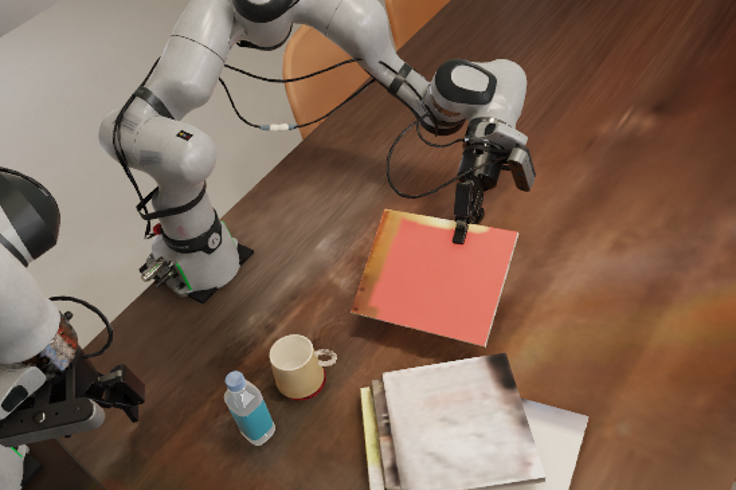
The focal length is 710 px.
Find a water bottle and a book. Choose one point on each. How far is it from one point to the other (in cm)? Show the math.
Water bottle: pixel (247, 410), depth ≈ 116.7 cm
Book: pixel (469, 445), depth ≈ 110.8 cm
Gap across the image ≈ 35.3 cm
Depth gap = 116.7 - 110.8 = 5.9 cm
Distance = √(gap across the image² + depth gap²) = √(35.3² + 5.9²) = 35.8 cm
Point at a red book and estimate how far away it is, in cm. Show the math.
Pixel: (435, 275)
Edge pixels: (369, 256), (502, 289)
Apparent size = √((502 - 369)² + (289 - 256)²) = 137 px
Real size ≈ 25.7 cm
Distance = focal length · real size / apparent size = 710 · 25.7 / 137 = 133.2 cm
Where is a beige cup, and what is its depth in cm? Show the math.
Pixel: (300, 373)
Edge pixels: (270, 353), (323, 380)
Apparent size = √((323 - 270)² + (380 - 353)²) = 59 px
Real size ≈ 11.2 cm
Distance = focal length · real size / apparent size = 710 · 11.2 / 59 = 134.8 cm
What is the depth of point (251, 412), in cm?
117.8
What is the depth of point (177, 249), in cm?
145.5
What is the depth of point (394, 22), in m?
2.41
